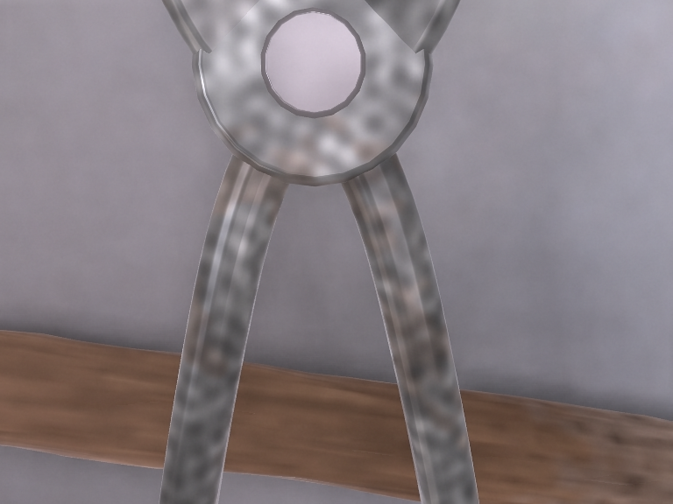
Operator: ok so the surface at (444, 431) and the surface at (475, 467), which one is further away from the camera in this shot
Robot: the surface at (475, 467)
Operator: Checking: how far is the surface at (230, 373) from the surface at (444, 431)? Answer in metres.
Robot: 0.024 meters
Operator: Depth of the surface at (220, 458) from the viewer? Answer in metres.
Robot: 0.063 meters
Operator: Report the depth value at the surface at (191, 474). Answer in metres.
Robot: 0.062 meters
